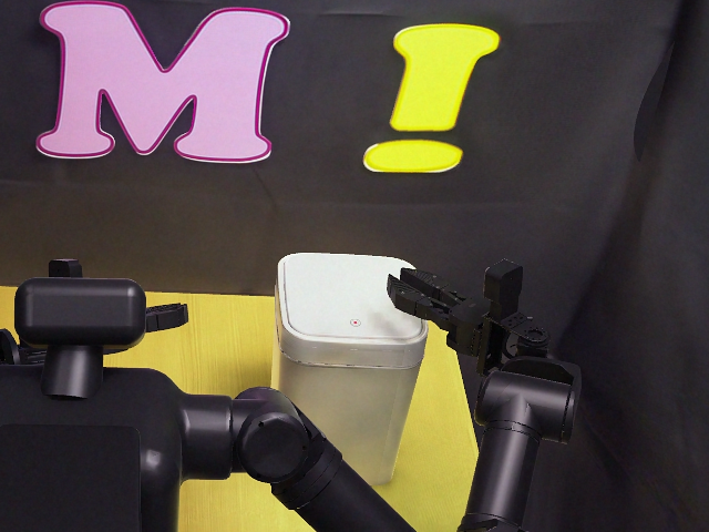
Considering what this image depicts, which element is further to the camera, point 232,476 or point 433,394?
point 433,394

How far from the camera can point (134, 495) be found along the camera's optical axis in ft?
5.62

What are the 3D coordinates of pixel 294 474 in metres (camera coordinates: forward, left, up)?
(1.985, 0.070, -0.243)

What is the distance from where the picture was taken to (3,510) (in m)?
1.68

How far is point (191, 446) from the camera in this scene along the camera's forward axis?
196.2 centimetres

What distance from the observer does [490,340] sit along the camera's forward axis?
2.35 metres

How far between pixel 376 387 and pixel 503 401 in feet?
1.11

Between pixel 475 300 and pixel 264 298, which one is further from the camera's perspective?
pixel 264 298

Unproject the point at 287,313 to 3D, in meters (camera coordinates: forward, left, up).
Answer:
(2.486, 0.098, -0.069)

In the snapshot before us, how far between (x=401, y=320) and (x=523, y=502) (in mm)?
425

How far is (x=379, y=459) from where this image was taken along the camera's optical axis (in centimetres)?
260.5

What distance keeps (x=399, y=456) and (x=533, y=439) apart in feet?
1.77

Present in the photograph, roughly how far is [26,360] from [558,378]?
0.72 m

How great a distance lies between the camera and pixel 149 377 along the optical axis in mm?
1988

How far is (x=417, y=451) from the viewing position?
8.911ft

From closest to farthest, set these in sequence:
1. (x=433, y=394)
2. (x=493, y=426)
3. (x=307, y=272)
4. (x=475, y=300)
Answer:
1. (x=493, y=426)
2. (x=475, y=300)
3. (x=307, y=272)
4. (x=433, y=394)

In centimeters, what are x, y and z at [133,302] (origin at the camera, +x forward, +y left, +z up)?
(194.2, 25.2, -4.1)

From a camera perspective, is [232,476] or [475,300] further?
[232,476]

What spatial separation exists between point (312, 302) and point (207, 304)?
49.3 centimetres

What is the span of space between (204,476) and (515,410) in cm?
44.0

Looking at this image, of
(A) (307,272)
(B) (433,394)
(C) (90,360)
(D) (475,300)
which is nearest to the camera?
(C) (90,360)

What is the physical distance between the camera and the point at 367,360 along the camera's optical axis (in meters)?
2.47

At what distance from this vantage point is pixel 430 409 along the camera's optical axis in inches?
110.38
